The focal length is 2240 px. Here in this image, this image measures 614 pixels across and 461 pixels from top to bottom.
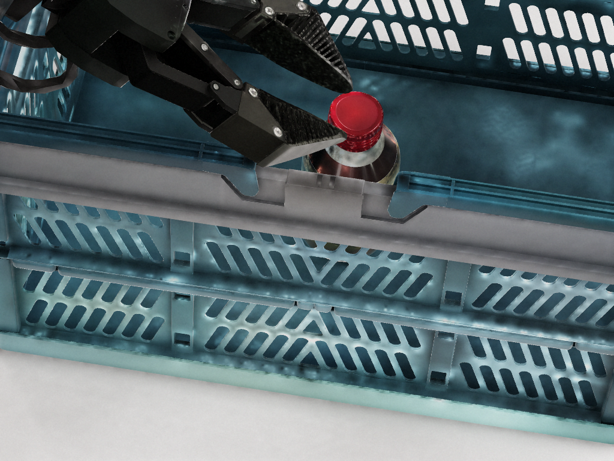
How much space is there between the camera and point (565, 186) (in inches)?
62.81

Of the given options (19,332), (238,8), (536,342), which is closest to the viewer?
(238,8)

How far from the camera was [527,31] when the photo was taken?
1.597 metres

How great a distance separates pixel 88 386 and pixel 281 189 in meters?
0.258

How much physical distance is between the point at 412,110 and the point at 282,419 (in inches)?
10.82

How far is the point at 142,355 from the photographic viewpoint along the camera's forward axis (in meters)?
1.480

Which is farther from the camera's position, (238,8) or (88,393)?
(88,393)

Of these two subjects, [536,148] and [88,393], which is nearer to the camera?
[88,393]

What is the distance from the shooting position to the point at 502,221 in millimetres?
1296

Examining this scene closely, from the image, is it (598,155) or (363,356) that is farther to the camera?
(598,155)

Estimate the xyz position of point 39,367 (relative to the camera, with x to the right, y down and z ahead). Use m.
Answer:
(-0.179, 0.092, 1.497)

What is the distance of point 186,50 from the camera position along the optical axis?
1195 mm

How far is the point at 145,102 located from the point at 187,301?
0.236 metres

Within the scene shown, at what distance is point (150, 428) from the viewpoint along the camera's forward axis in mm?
1474

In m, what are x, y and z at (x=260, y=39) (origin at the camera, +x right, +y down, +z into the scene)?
(-0.026, -0.107, 1.251)

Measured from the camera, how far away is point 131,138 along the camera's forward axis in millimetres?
1298

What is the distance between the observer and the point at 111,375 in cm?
149.6

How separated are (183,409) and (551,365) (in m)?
0.246

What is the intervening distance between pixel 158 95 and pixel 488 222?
22.4cm

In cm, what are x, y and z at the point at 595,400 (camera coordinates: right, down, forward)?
(19.3, 11.3, 149.5)

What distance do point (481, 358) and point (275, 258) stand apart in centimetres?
18.2

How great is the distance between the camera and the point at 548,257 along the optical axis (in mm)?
1318

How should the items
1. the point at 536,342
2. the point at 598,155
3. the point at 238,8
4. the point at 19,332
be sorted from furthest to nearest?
the point at 598,155
the point at 19,332
the point at 536,342
the point at 238,8
